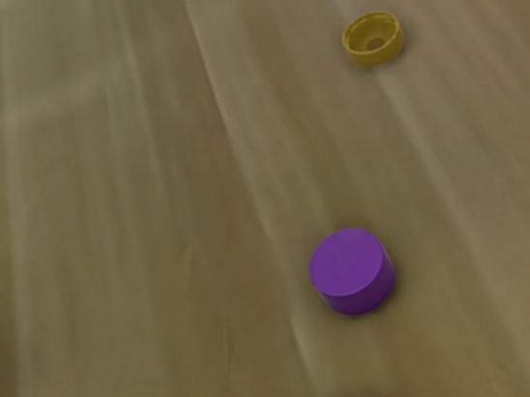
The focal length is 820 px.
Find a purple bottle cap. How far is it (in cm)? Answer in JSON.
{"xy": [366, 283], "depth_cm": 31.6}
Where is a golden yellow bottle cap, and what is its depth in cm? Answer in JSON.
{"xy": [362, 43], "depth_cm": 41.9}
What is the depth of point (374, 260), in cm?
32.1
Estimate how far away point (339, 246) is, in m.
0.33
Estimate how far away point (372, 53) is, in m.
0.40
